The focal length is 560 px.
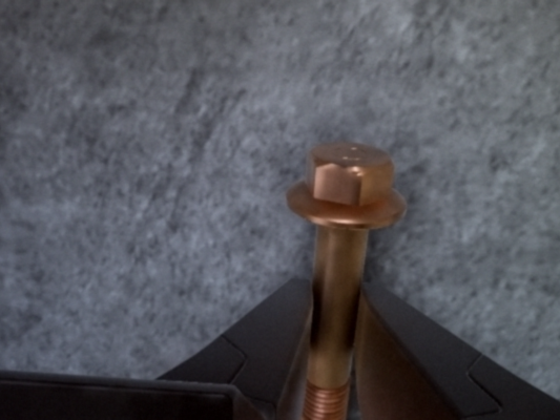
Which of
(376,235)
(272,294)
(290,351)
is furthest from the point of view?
(376,235)

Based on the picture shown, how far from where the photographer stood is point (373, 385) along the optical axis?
0.289 feet

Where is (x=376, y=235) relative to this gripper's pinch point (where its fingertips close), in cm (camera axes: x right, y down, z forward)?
(1.0, -1.4, 0.5)

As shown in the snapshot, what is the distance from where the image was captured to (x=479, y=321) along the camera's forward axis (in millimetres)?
120

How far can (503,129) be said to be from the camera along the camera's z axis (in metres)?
0.11

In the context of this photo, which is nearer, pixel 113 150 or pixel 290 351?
pixel 290 351

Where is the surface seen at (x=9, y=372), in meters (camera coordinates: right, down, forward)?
(-0.017, 0.010, 0.036)

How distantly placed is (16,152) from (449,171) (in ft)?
0.28

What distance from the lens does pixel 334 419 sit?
0.362 ft

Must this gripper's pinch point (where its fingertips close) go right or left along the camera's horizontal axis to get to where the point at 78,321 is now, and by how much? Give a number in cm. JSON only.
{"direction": "left", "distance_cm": 5.4}

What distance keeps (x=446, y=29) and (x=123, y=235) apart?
0.245ft

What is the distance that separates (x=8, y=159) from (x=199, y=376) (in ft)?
0.24

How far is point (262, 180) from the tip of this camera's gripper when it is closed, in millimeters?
28

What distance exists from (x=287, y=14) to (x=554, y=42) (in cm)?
4.9

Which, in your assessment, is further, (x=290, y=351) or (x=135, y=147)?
(x=135, y=147)

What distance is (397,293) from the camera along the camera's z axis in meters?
0.12

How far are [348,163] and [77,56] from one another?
0.183ft

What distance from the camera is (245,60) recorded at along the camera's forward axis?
0.10m

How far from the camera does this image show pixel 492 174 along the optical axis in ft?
0.36

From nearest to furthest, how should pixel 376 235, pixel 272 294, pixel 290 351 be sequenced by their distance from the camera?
pixel 290 351 → pixel 272 294 → pixel 376 235

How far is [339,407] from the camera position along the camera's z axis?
0.360 feet

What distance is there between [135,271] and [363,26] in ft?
0.22

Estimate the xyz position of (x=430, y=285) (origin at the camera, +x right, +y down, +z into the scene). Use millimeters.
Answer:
(32, 16, 118)

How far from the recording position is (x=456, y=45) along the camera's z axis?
10.2cm

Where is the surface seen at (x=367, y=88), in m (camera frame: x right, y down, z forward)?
(0.016, -0.023, 0.105)
